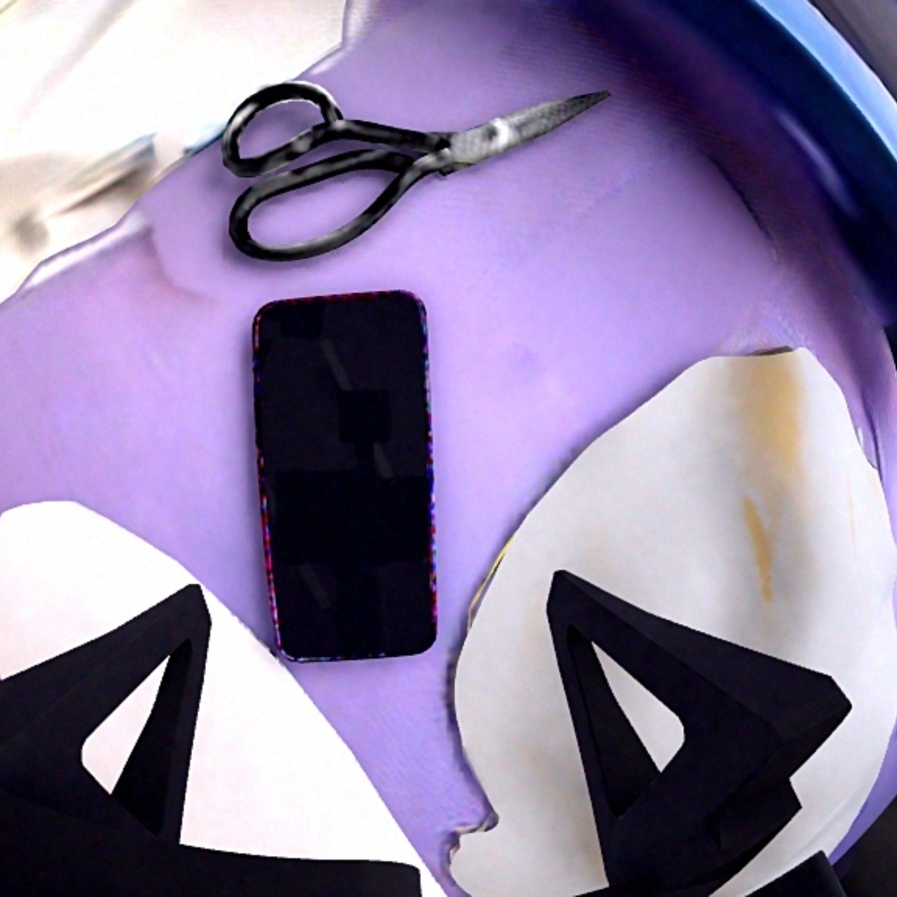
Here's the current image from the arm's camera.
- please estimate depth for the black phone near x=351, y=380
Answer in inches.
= 7.4
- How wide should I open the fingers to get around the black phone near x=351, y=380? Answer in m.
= 0.072
